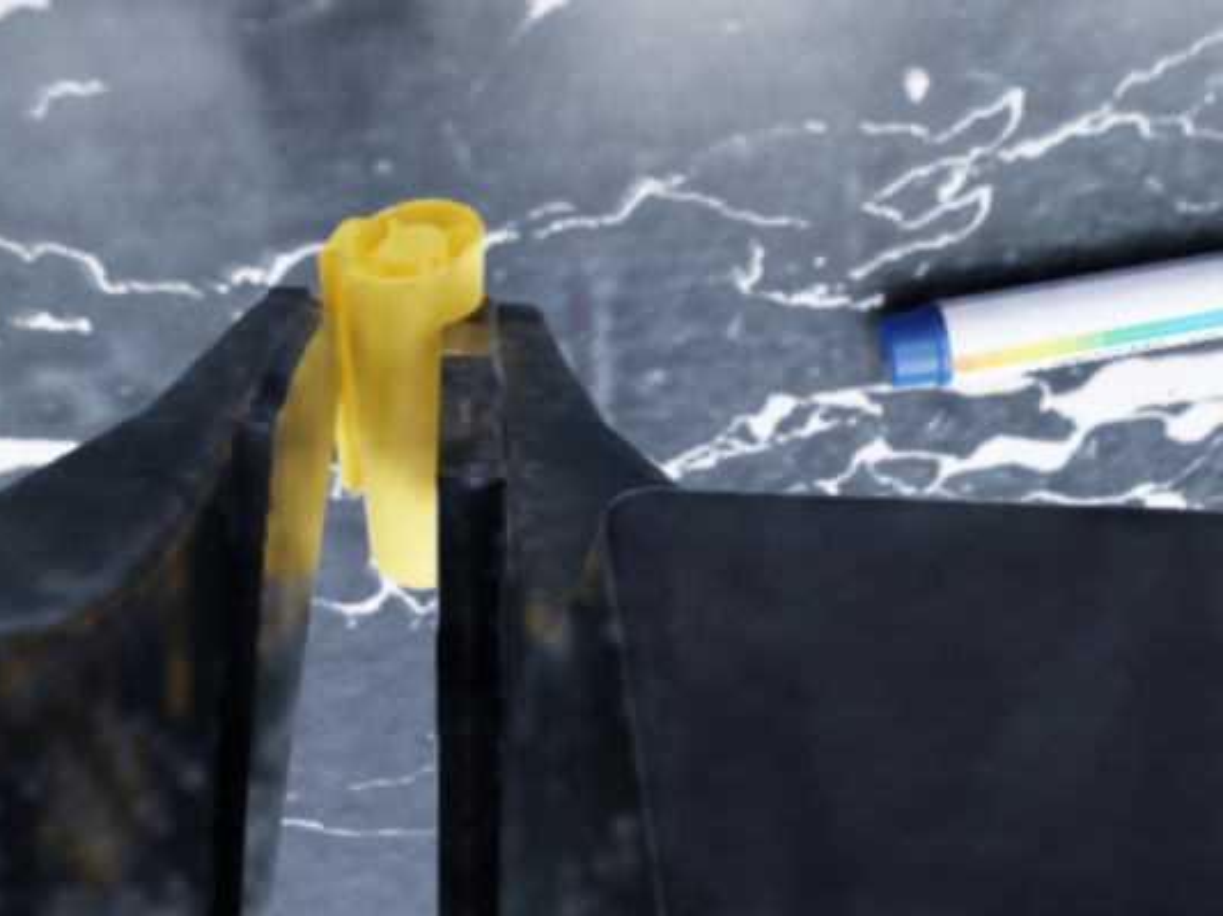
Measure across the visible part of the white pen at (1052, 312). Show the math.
Actual size ≈ 1.0 cm
Opposite edges: (1047, 282), (1061, 364)
Size in the image = √((1061 − 1047)² + (364 − 282)²) = 83 px
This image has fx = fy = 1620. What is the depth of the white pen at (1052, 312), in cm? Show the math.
Depth = focal length × actual size / size in the image = 1620 × 1.0 / 83 = 19.5 cm
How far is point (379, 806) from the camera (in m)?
0.278
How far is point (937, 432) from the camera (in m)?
0.221
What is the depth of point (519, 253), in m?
0.194
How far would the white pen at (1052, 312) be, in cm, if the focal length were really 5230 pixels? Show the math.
Depth = focal length × actual size / size in the image = 5230 × 1.0 / 83 = 63.0 cm
